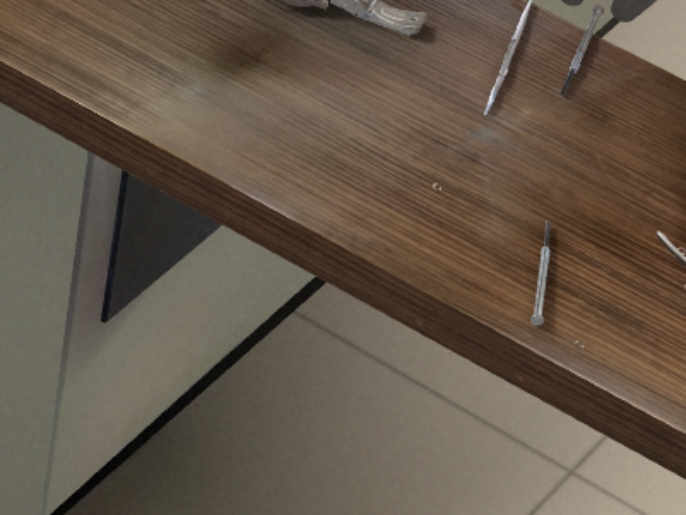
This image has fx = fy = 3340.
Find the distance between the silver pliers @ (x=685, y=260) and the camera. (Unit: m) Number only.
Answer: 2.19
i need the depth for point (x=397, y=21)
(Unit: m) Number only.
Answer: 2.34
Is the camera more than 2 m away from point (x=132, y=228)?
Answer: Yes
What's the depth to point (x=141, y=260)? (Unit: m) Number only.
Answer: 3.01
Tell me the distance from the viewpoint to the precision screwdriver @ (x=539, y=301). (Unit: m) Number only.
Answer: 2.14
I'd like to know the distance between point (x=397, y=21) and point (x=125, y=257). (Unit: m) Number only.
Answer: 0.70
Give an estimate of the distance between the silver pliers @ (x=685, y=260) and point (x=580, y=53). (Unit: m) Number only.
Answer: 0.21
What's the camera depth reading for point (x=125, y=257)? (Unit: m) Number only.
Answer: 2.97
